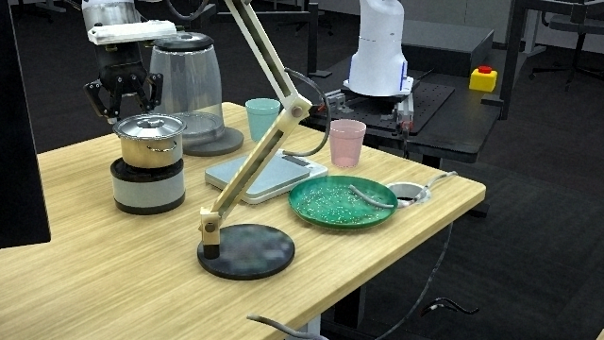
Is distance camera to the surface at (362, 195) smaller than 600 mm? No
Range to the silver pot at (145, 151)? 974 mm
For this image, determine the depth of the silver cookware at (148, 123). 995 mm
